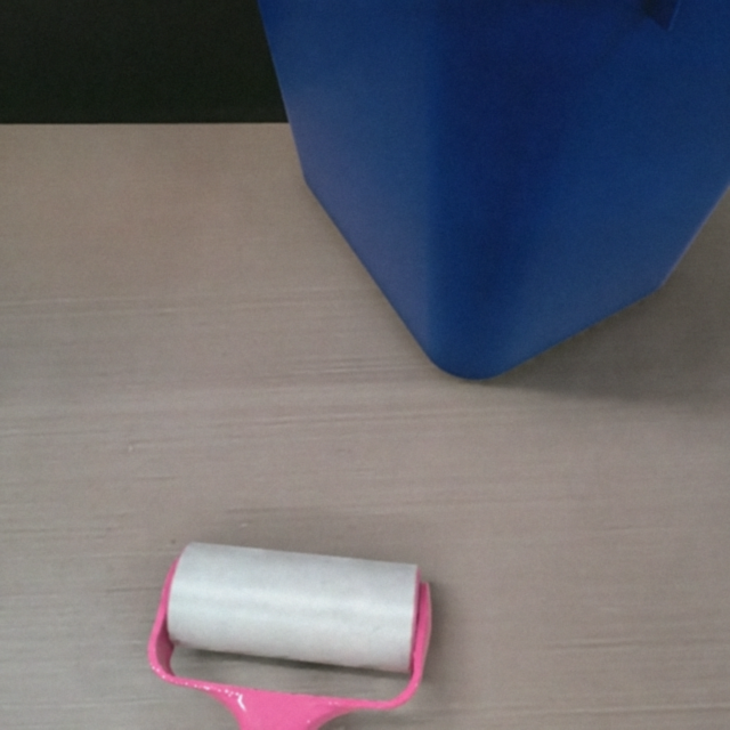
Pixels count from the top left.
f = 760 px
**Tell me the distance from the viewpoint to the pink lint roller handle at x=318, y=712. Tell me briefly.**
Somewhere near 28.5 centimetres.

**Estimate the distance that separates the pink lint roller handle at x=318, y=712 and the white cylindrical roll at x=307, y=593. Tell me briefly.**
About 4.3 centimetres, straight-line.

**Is the surface at x=0, y=546 set back farther from the camera than the white cylindrical roll at x=307, y=593? Yes or no?**
yes

**How much distance lies between the surface at x=608, y=549 and the surface at x=157, y=226, point to point? Tell me briefly.**
Best guess: 30.6 centimetres.

**Give an estimate of the distance between the surface at x=215, y=561 and the surface at x=0, y=546. Tell me briefly.**
About 12.2 centimetres apart.

**What is the true 3D distance from the surface at x=368, y=111 to the surface at x=45, y=580? Tell me briefly.**
Best guess: 25.6 centimetres.

**How far away from the viewer does the surface at x=157, y=226 sit? Tell me briefly.**
45.4 centimetres from the camera.

**Compute the depth of the surface at x=45, y=580 in camera coordinates. Tell me briefly.**
Estimated at 35.5 centimetres.

